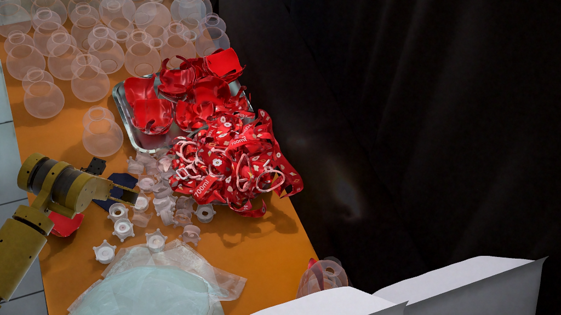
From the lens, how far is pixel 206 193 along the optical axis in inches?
59.23

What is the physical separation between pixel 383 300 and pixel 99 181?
0.559 metres

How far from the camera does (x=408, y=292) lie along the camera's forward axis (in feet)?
3.644

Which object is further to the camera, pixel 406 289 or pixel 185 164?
pixel 185 164

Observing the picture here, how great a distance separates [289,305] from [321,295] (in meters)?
0.055

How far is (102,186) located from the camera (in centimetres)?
119.8

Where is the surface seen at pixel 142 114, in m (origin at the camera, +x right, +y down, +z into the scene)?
(-0.360, -0.113, 1.660)

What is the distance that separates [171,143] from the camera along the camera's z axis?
5.460 ft

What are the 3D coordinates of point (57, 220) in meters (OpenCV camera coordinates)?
(-0.524, 0.148, 1.504)

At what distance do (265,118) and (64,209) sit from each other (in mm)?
719

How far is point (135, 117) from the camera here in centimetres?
163.9

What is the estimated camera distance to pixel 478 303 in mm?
1090

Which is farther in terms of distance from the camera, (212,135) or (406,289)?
(212,135)

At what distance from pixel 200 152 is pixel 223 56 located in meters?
0.344

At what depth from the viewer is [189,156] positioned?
1.580m

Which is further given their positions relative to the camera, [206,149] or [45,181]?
[206,149]

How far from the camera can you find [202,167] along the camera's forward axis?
1515mm
